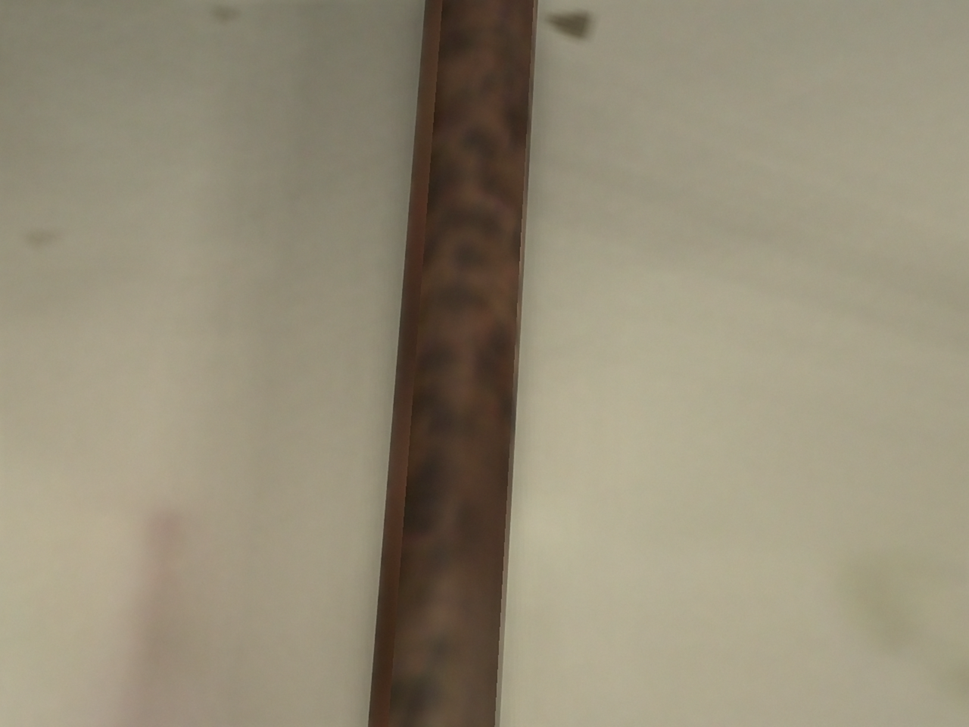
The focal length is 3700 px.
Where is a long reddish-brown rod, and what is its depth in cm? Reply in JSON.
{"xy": [492, 114], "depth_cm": 59.3}
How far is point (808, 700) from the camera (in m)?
0.558
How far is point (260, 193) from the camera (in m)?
0.600
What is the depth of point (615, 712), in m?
0.551
